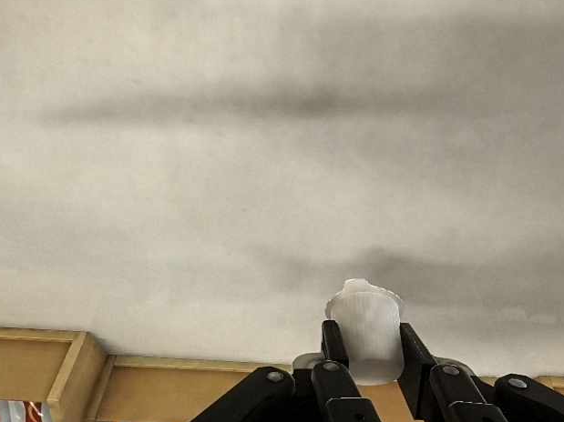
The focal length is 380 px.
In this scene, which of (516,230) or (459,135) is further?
(516,230)

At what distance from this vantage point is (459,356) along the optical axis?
0.905 feet

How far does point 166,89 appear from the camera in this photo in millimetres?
141

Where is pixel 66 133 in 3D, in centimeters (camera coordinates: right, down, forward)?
(-8.4, -3.0, 15.8)

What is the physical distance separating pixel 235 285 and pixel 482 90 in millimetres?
160

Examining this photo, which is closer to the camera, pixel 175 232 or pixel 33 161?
pixel 33 161

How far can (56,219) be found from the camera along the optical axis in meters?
0.195

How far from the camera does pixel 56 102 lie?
0.148 m

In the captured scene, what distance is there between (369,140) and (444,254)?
8.3cm

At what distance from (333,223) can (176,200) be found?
74 mm

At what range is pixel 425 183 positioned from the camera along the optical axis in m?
0.161

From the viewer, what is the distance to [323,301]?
233 millimetres

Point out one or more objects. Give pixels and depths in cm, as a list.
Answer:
- creamer cup (377, 335): 14.2 cm

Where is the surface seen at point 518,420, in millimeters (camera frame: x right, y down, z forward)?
(68, 61, 103)

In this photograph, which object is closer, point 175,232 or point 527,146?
point 527,146

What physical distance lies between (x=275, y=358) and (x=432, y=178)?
8.01 inches

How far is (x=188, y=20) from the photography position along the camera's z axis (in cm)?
12.4

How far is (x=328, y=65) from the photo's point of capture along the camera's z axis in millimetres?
130
